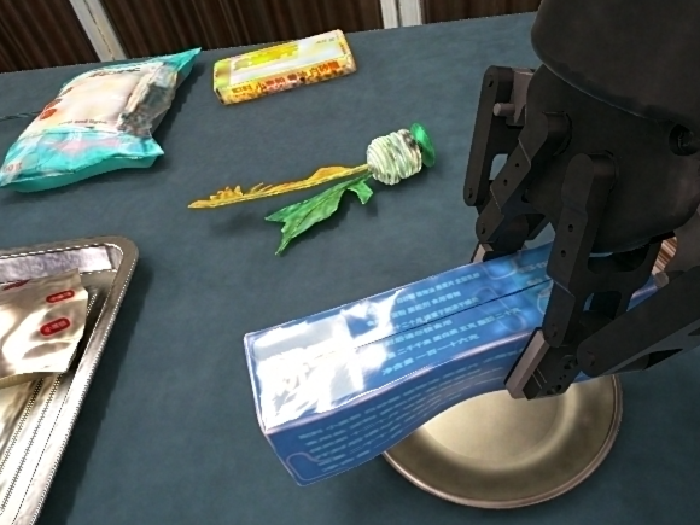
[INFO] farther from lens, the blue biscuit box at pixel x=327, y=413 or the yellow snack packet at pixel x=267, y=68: yellow snack packet
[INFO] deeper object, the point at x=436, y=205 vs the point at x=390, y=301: point at x=436, y=205
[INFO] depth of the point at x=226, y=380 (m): 0.343
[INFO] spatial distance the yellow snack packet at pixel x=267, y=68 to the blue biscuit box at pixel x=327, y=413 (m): 0.476
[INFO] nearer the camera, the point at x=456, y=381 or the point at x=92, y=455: point at x=456, y=381
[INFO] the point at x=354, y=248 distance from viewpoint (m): 0.404
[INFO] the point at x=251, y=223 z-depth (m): 0.445
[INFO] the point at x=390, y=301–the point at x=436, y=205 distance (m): 0.204
